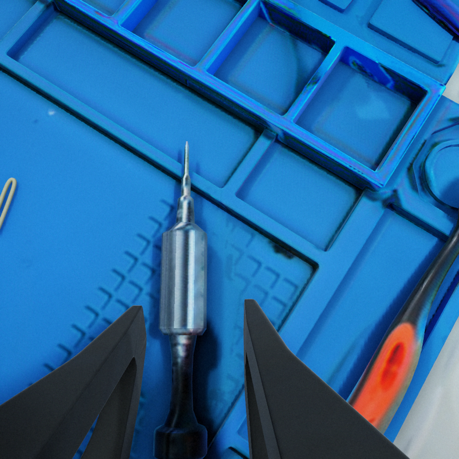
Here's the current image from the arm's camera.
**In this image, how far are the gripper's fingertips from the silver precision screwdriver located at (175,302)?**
roughly 14 mm

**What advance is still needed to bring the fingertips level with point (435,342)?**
roughly 11 mm

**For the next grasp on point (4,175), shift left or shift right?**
left

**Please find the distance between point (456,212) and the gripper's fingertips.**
roughly 107 mm

